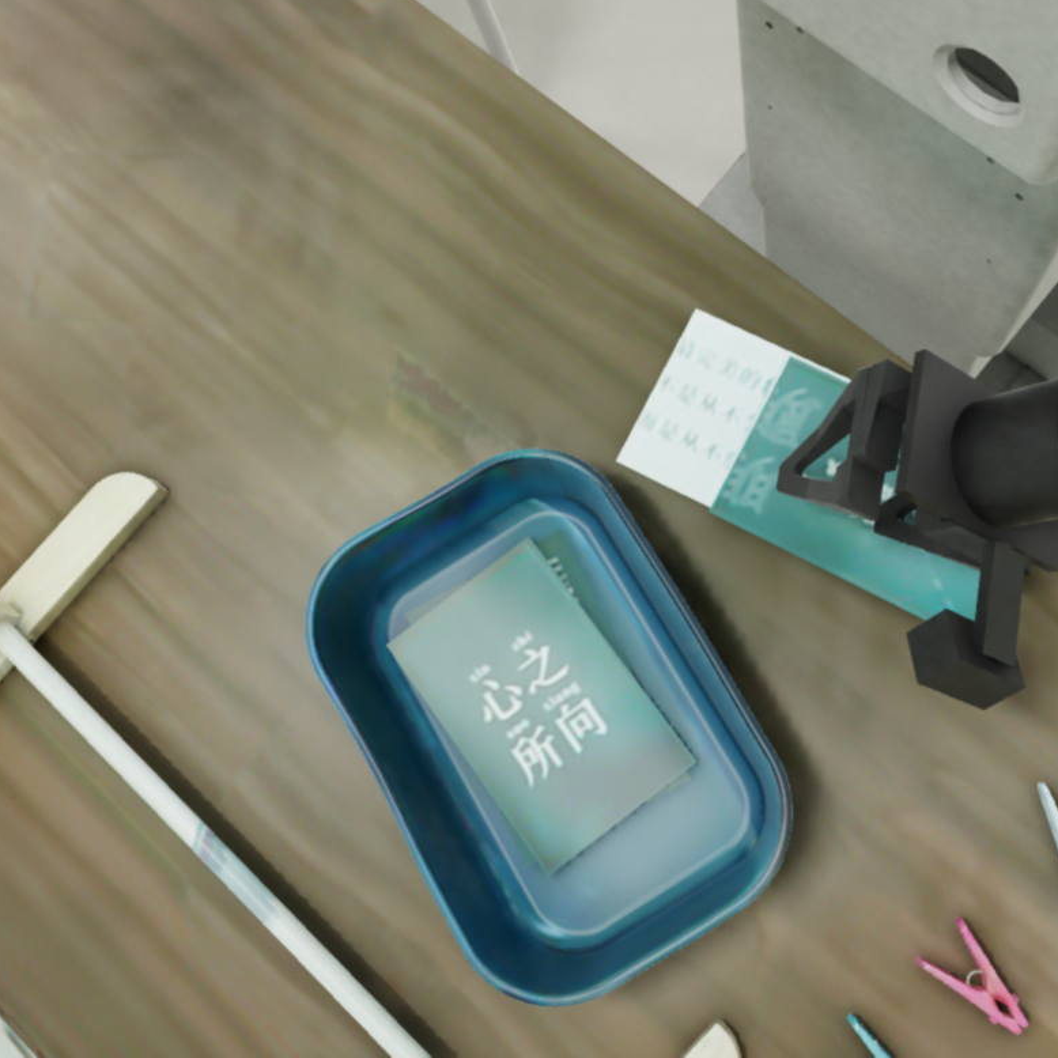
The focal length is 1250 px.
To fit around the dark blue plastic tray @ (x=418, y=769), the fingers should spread 16.9cm.
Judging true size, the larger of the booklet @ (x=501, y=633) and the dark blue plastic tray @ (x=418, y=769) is the dark blue plastic tray.
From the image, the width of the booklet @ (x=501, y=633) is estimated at 9.4cm.
